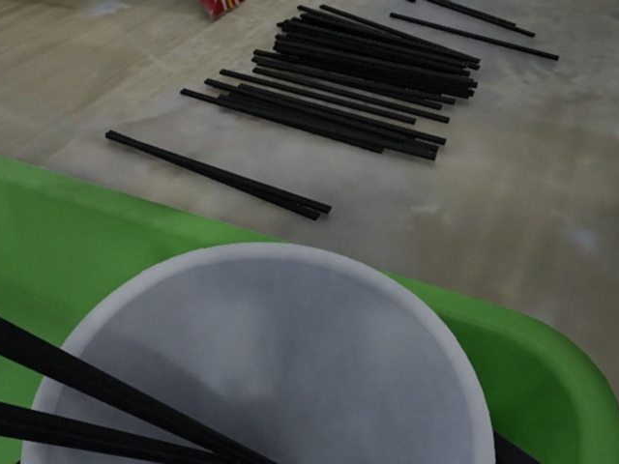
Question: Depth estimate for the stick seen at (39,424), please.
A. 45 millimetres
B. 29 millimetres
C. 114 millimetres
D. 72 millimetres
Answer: D. 72 millimetres

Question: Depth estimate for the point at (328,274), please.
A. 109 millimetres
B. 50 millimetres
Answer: A. 109 millimetres

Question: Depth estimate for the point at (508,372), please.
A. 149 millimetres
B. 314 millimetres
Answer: A. 149 millimetres

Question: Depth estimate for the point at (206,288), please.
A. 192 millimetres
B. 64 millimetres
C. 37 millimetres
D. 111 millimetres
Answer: D. 111 millimetres

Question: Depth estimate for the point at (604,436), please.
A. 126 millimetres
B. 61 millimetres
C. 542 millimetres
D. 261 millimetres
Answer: A. 126 millimetres

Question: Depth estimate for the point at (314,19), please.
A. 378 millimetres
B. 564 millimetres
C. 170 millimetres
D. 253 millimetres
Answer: A. 378 millimetres

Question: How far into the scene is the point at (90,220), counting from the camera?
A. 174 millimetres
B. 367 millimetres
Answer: A. 174 millimetres

